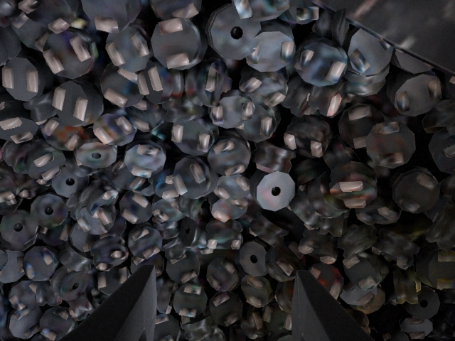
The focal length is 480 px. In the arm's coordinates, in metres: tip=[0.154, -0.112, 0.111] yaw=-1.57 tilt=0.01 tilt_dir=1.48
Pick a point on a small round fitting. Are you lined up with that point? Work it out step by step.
Small round fitting: at (229, 160)
Going straight down, the gripper lands at: (231, 111)
Gap right in the image ≈ 0.000 m
Gap up in the image ≈ -0.026 m
Image right, in the arm's axes = (cos(yaw), sin(yaw)) = (cos(-1.57), sin(-1.57)) = (0.001, -1.000)
Image up, in the arm's axes = (-sin(yaw), cos(yaw)) = (1.000, 0.001)
Move = gap right × image right + gap up × image up = 0.000 × (0.001, -1.000) + (-0.026) × (1.000, 0.001) = (-0.026, 0.000) m
Target = tip + move = (0.154, -0.112) + (-0.026, 0.000) = (0.128, -0.112) m
Distance to move = √((-0.026)² + 0.000²) = 0.026 m
Lined up (within 0.02 m)? 0.026 ≥ 0.02, so no
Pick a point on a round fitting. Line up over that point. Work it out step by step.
Round fitting: at (106, 212)
Going straight down, the gripper lands at: (231, 111)
Gap right in the image ≈ -0.068 m
Gap up in the image ≈ -0.074 m
Image right, in the arm's axes = (cos(yaw), sin(yaw)) = (cos(-1.57), sin(-1.57)) = (0.001, -1.000)
Image up, in the arm's axes = (-sin(yaw), cos(yaw)) = (1.000, 0.001)
Move = gap right × image right + gap up × image up = -0.068 × (0.001, -1.000) + (-0.074) × (1.000, 0.001) = (-0.074, 0.068) m
Target = tip + move = (0.154, -0.112) + (-0.074, 0.068) = (0.080, -0.044) m
Distance to move = √((-0.074)² + 0.068²) = 0.100 m
Lined up already (within 0.02 m)? 0.100 ≥ 0.02, so no
